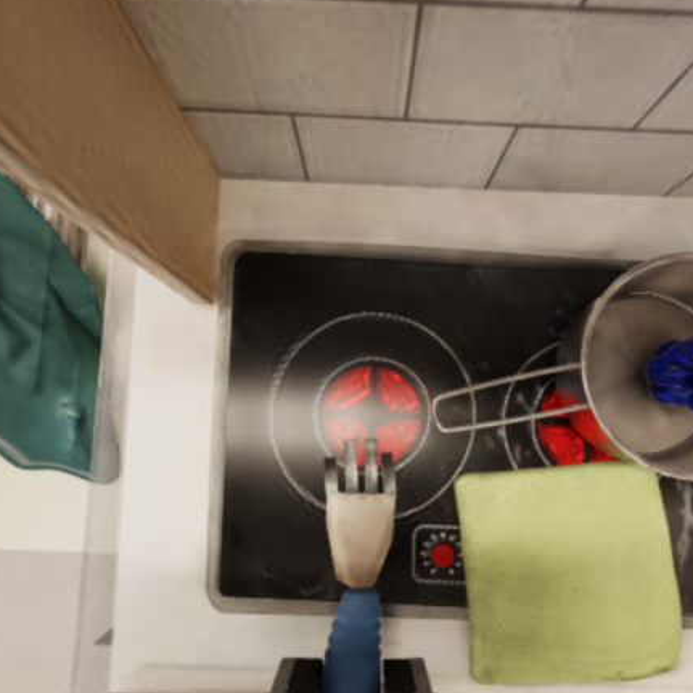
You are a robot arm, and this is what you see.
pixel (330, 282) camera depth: 0.178 meters
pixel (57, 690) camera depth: 0.550 meters
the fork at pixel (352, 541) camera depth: 0.096 meters
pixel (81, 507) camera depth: 0.654 meters
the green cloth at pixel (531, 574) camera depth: 0.126 meters
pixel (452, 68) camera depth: 0.140 meters
